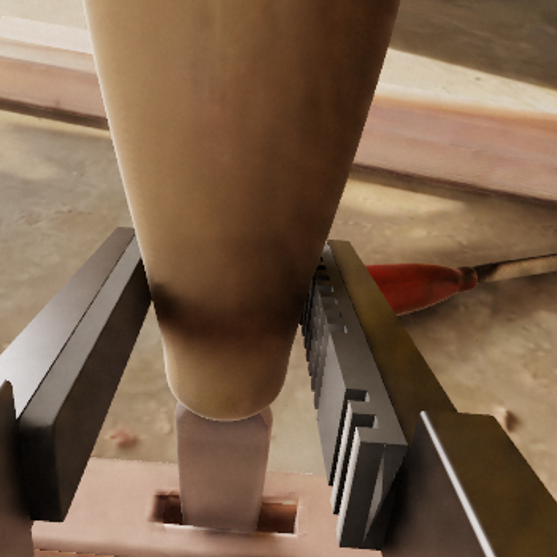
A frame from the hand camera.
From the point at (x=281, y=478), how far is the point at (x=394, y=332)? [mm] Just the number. 130
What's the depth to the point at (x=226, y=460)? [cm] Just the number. 13.5
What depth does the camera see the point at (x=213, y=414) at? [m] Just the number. 0.100
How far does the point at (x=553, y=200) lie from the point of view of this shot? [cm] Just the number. 41.5
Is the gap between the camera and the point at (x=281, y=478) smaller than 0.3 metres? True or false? True
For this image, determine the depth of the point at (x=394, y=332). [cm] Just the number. 6.6
